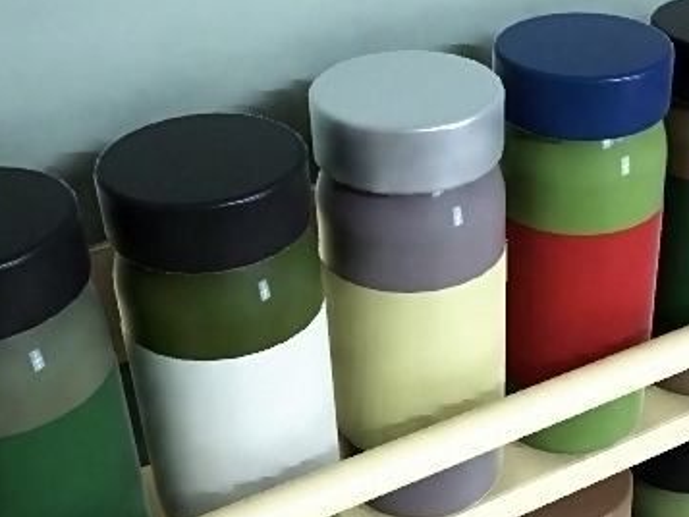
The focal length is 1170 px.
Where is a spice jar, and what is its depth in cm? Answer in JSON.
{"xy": [188, 284], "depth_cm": 23.3}
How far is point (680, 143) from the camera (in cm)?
30.0
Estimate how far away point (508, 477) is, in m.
0.315
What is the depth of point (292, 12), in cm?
28.2
